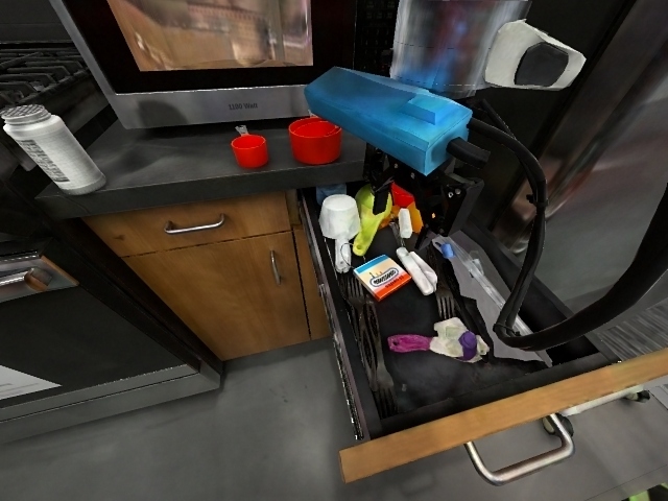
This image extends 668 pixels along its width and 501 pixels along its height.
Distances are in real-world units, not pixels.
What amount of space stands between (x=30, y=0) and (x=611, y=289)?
1148 mm

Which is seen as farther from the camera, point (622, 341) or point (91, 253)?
point (622, 341)

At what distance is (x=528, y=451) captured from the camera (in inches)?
31.70

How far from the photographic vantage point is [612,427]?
2.790ft

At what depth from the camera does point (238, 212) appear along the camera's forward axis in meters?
0.467

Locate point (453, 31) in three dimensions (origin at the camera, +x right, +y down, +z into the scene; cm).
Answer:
(7.6, -13.9, 15.3)

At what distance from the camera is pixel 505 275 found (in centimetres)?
35.9

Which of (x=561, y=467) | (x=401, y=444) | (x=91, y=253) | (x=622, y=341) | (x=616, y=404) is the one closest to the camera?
(x=401, y=444)

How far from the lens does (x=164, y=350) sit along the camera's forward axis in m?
0.609

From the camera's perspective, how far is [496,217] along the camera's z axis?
16.77 inches

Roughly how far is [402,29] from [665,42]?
0.253 meters

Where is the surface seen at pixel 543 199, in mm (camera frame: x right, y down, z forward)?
(150, -36, 172)

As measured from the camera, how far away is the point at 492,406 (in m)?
0.205

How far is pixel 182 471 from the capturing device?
0.770 meters

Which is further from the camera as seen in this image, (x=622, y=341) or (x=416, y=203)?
(x=622, y=341)

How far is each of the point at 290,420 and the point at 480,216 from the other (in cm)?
90.1

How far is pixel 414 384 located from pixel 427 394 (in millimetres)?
16
